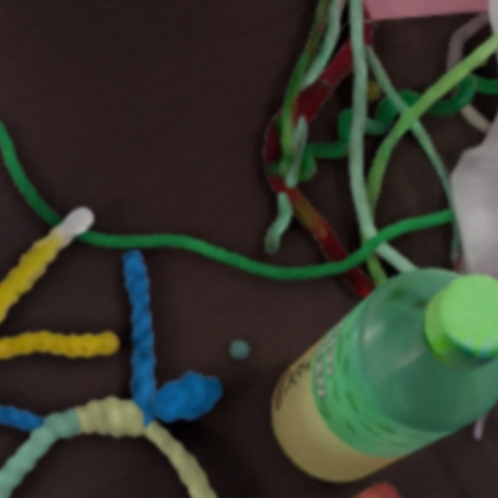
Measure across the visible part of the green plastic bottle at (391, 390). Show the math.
True span ≈ 5.9 cm
Endpoints: (340, 320), (430, 444)
Span in the image = √((430 - 340)² + (444 - 320)²) = 153 px
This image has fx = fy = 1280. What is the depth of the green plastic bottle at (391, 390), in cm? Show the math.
Depth = focal length × true span / span in the image = 1280 × 5.9 / 153 = 49.4 cm
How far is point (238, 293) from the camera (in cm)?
64.5
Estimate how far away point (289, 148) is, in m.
0.66
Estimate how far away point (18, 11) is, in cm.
68.3
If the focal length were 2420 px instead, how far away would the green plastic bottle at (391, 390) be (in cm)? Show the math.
Depth = focal length × true span / span in the image = 2420 × 5.9 / 153 = 93.3 cm
